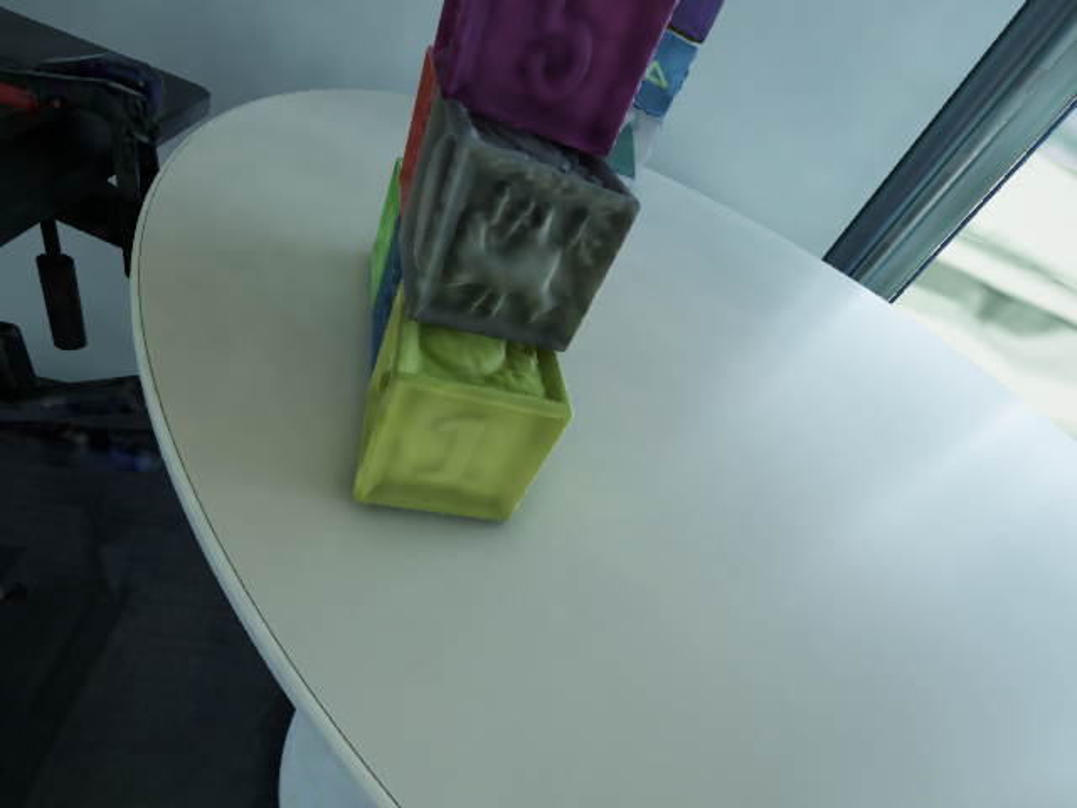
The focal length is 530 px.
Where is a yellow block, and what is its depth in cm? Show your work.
Position in the image: (488, 433)
Endpoints: (438, 511), (490, 338)
Size in pixels = sqrt((490 - 438)**2 + (511 - 338)**2) = 181 px
True size ~ 6.0 cm
Depth = focal length * true size / size in pixels = 530 * 6.0 / 181 = 17.6 cm
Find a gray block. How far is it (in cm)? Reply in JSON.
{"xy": [502, 219], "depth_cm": 14.7}
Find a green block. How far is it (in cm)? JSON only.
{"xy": [382, 239], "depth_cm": 27.0}
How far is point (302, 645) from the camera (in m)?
0.134
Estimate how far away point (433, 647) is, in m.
0.147
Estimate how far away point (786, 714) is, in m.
0.178
